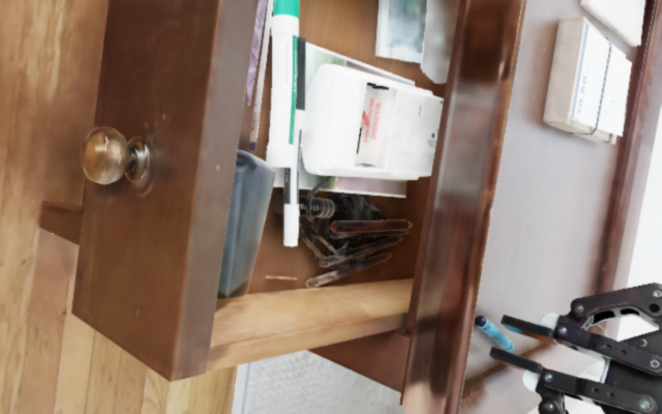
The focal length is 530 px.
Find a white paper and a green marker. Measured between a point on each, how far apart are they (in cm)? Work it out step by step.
White paper: pixel (584, 107), depth ≈ 42.0 cm
Green marker: pixel (283, 39), depth ≈ 32.3 cm
Offset in the image plane ≈ 23.2 cm
Depth offset = 42.0 - 32.3 = 9.7 cm
Straight-line distance = √(offset in the image plane² + depth offset²) = √(23.2² + 9.7²) = 25.1 cm
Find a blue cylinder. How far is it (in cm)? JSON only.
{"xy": [481, 320], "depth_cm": 37.7}
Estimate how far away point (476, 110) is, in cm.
31.7
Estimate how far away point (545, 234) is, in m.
0.469
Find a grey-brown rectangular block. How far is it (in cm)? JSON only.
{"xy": [561, 59], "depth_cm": 40.7}
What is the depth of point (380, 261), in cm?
45.4
